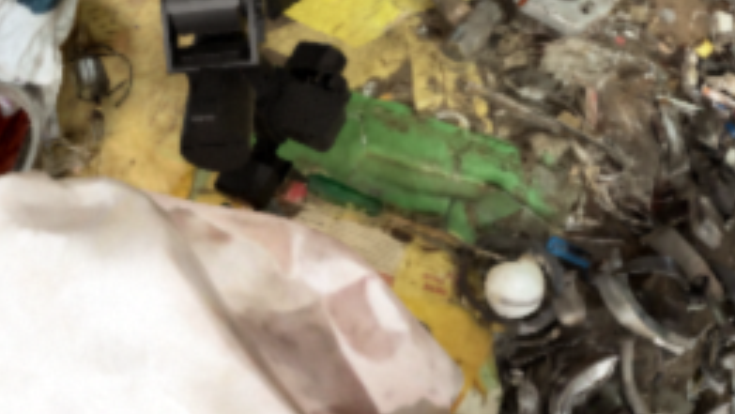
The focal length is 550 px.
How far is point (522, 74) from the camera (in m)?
0.782
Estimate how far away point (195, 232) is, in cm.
29.1
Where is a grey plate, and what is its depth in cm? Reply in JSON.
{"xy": [556, 18], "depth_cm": 78.3}
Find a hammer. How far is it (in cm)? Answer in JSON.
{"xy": [466, 38], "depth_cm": 76.7}
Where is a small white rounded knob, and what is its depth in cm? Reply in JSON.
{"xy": [502, 285], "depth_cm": 63.6}
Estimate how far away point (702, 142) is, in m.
0.758
